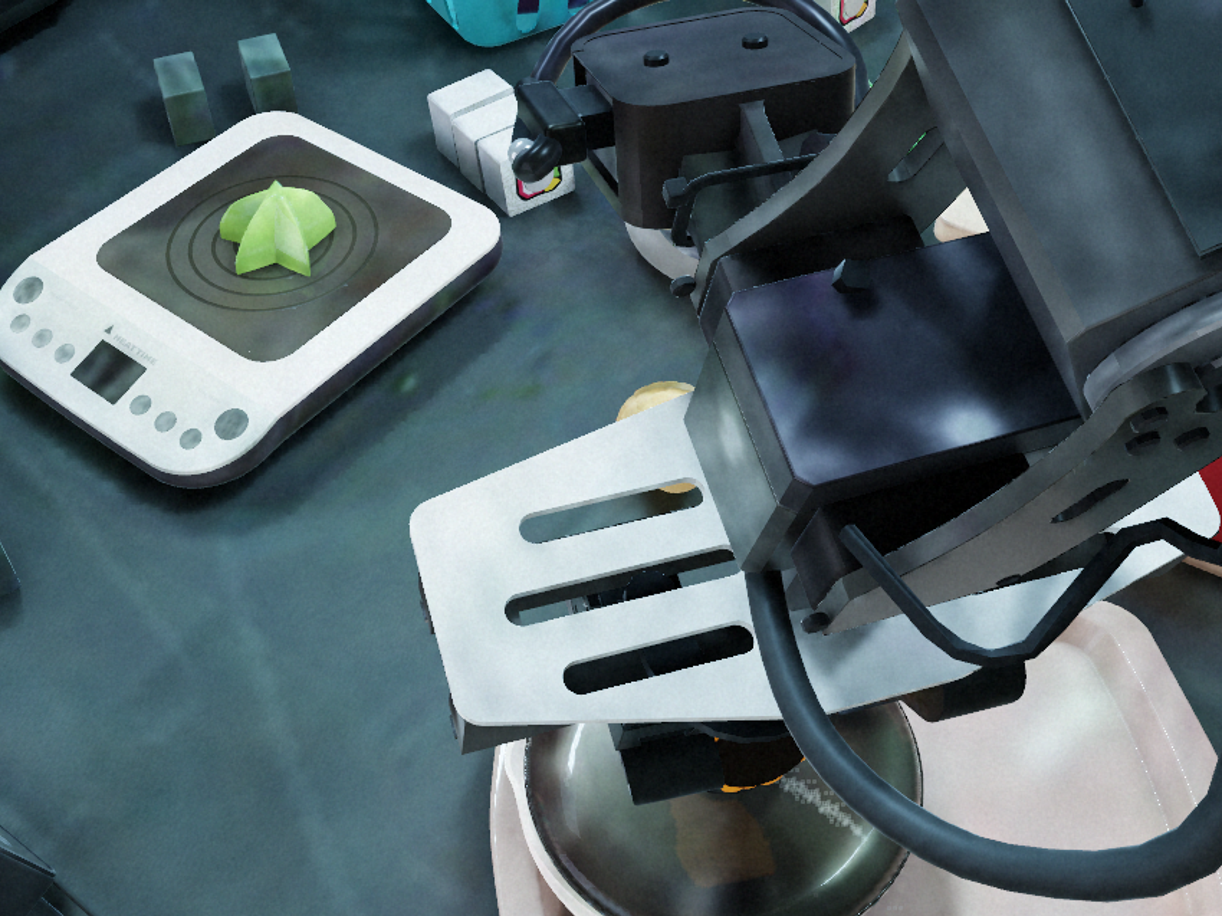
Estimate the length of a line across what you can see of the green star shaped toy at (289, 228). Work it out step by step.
Physical size ≈ 4.7 cm
Edges: (220, 227), (333, 229)
Size in the image = sqrt((333 - 220)^2 + (229 - 227)^2) = 113 px
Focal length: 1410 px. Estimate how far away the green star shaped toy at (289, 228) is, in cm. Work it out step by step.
Distance from the camera = focal length * physical size / size in the image = 1410 * 4.7 / 113 = 58.6 cm
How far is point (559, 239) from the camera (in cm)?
64.0
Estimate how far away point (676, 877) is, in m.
0.384
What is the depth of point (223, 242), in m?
0.597
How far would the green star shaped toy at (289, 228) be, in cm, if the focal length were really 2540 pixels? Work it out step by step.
Distance from the camera = focal length * physical size / size in the image = 2540 * 4.7 / 113 = 105.6 cm
